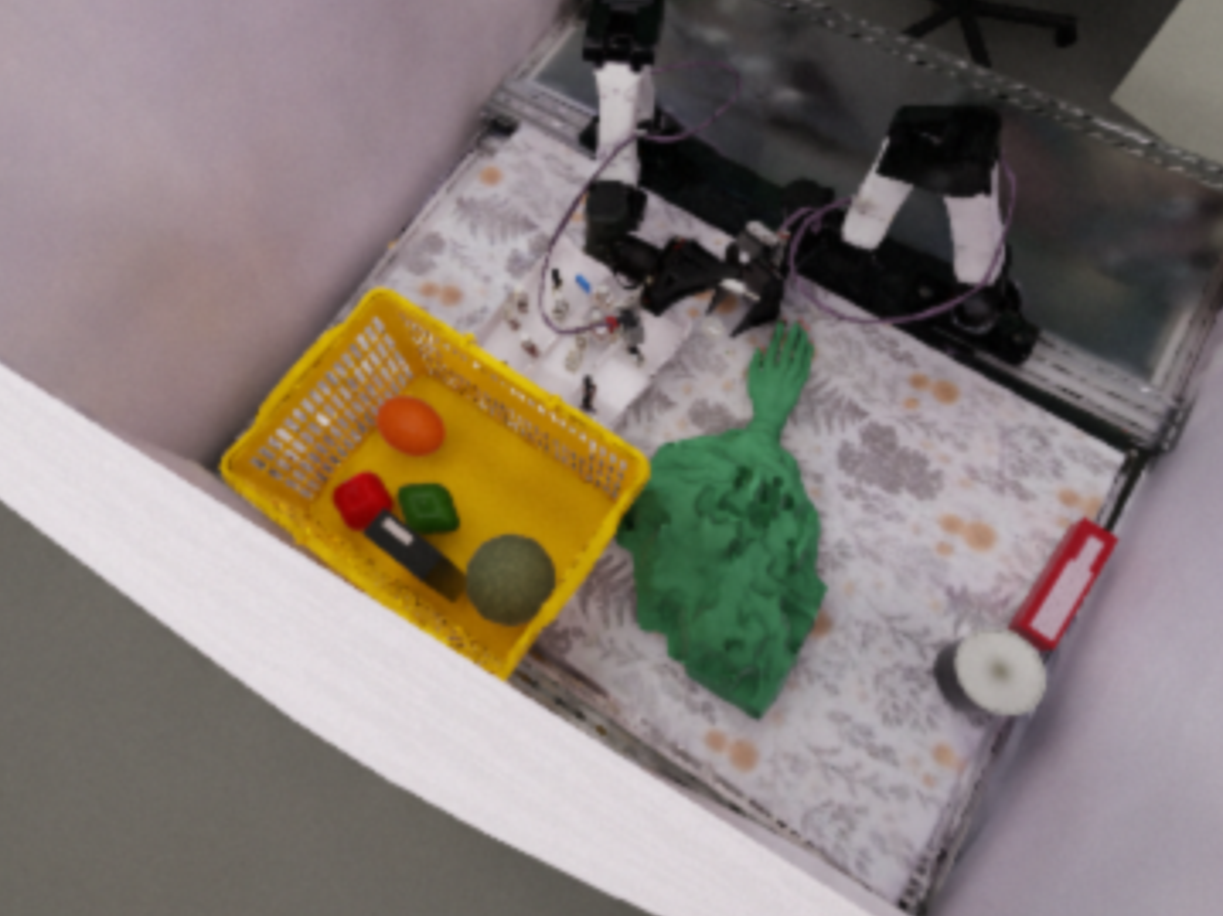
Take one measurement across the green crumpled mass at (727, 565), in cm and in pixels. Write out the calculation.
Physical span ≈ 38.4 cm
Opposite edges: (695, 436), (764, 714)
Span in pixels = √((764 − 695)² + (714 − 436)²) = 286 px
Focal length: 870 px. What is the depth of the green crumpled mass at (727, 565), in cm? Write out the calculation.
Distance from the camera = focal length × physical span ÷ span in pixels = 870 × 38.4 ÷ 286 = 116.8 cm
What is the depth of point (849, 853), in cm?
109.2
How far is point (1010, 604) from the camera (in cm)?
118.9
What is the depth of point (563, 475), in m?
1.289
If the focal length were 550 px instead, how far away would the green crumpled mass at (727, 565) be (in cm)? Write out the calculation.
Distance from the camera = focal length × physical span ÷ span in pixels = 550 × 38.4 ÷ 286 = 73.8 cm
